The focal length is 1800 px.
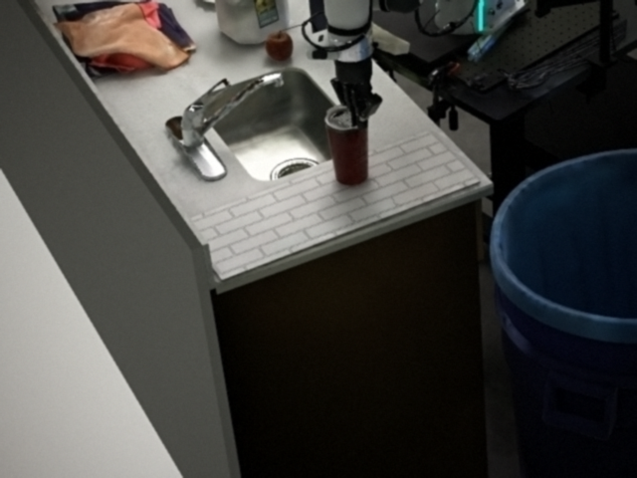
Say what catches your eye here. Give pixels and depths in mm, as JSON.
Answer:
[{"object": "crumpled cloth", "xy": [123, 34], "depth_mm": 4120}, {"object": "dark red tumbler", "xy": [342, 151], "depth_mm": 3645}, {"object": "red apple", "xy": [279, 47], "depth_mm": 4076}, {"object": "white tile pattern mat", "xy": [255, 233], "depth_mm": 3607}, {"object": "faucet spout", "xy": [197, 136], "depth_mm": 3826}]

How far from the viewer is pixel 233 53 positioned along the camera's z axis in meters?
4.157

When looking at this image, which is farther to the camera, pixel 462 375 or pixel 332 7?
pixel 462 375

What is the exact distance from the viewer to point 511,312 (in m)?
3.577

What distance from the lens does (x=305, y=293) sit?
3.633 metres

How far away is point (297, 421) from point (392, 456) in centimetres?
30.2

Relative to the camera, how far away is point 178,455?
428.1cm

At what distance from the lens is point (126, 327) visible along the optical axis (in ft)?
14.243

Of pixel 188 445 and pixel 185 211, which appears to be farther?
pixel 188 445

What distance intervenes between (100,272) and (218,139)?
2.284 feet

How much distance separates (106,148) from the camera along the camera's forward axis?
3.847 metres

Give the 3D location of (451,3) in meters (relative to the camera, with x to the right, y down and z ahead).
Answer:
(0.309, -0.547, 4.180)

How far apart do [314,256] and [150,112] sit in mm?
641

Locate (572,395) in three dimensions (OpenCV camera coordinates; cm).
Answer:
(50.1, 30.9, 354.6)

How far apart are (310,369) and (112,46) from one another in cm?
90.8

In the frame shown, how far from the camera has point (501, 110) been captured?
4035mm

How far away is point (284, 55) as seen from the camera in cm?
408.7

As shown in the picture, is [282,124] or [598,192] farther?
[282,124]
